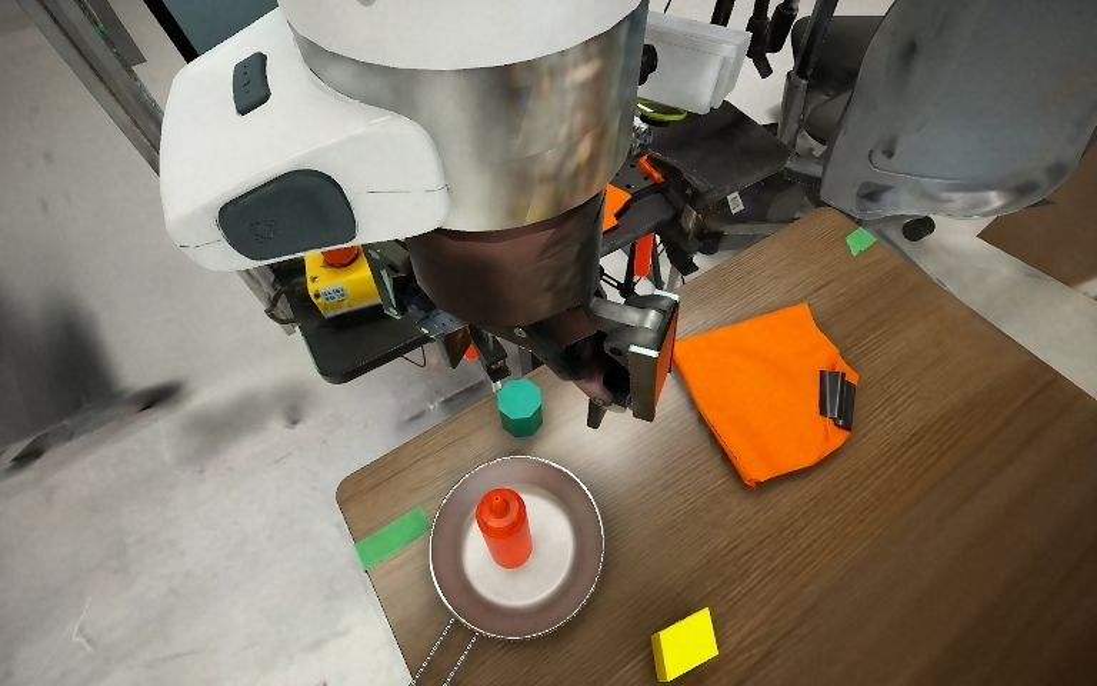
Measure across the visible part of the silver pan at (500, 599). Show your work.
Real size ≈ 12.5 cm
Opposite edges: (430, 565), (595, 588)
Size in pixels = √((595 - 430)² + (588 - 565)²) = 167 px
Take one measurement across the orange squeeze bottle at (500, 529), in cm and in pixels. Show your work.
Real size ≈ 3.3 cm
Opposite edges: (483, 536), (528, 520)
Size in pixels = √((528 - 483)² + (536 - 520)²) = 48 px
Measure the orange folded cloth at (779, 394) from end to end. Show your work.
Real size ≈ 14.7 cm
Opposite edges: (740, 321), (816, 462)
Size in pixels = √((816 - 740)² + (462 - 321)²) = 160 px
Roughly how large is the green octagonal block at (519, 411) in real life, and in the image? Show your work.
Real size ≈ 5.3 cm
Opposite edges: (517, 380), (522, 437)
Size in pixels = √((522 - 517)² + (437 - 380)²) = 57 px
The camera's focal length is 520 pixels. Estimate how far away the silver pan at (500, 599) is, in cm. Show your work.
Distance = focal length × real size / size in pixels = 520 × 12.5 / 167 = 38.9 cm
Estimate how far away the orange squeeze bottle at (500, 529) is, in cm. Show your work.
Distance = focal length × real size / size in pixels = 520 × 3.3 / 48 = 35.8 cm
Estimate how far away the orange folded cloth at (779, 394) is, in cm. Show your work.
Distance = focal length × real size / size in pixels = 520 × 14.7 / 160 = 47.8 cm
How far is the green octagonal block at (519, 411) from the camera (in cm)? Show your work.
Distance = focal length × real size / size in pixels = 520 × 5.3 / 57 = 48.4 cm
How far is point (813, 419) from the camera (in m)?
0.458
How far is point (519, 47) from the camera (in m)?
0.099
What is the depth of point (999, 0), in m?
0.698
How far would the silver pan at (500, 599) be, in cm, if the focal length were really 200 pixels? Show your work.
Distance = focal length × real size / size in pixels = 200 × 12.5 / 167 = 15.0 cm
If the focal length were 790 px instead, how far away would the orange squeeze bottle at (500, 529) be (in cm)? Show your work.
Distance = focal length × real size / size in pixels = 790 × 3.3 / 48 = 54.3 cm
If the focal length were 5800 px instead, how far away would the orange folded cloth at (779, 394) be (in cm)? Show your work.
Distance = focal length × real size / size in pixels = 5800 × 14.7 / 160 = 532.9 cm
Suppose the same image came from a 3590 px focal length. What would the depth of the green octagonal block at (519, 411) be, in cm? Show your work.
Distance = focal length × real size / size in pixels = 3590 × 5.3 / 57 = 333.8 cm
